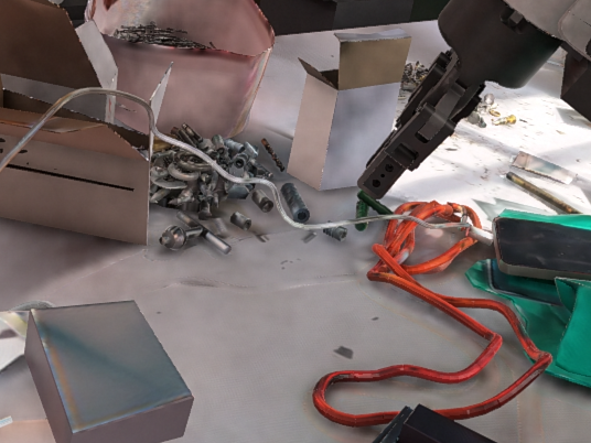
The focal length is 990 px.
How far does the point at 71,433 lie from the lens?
397 mm

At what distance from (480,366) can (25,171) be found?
0.995 feet

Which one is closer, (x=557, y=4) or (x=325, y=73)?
(x=557, y=4)

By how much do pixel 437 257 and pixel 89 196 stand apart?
23.4cm

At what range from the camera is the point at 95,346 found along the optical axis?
438 mm

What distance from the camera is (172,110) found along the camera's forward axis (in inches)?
30.58

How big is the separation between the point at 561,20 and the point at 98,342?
0.34 metres

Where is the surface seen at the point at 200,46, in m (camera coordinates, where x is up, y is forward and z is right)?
(0.163, 0.930, -0.089)

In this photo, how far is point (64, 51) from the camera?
0.66 m

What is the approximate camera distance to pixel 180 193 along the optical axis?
0.70 metres

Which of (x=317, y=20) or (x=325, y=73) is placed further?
(x=317, y=20)

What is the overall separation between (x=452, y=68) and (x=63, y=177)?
0.26 m

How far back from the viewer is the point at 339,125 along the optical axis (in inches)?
28.76

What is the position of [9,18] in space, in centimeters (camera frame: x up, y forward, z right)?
(13.0, 64.0, -18.3)

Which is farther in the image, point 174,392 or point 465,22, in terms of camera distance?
point 465,22

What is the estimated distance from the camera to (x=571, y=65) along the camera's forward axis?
65.2 centimetres

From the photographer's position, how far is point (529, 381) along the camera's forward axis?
1.745 ft
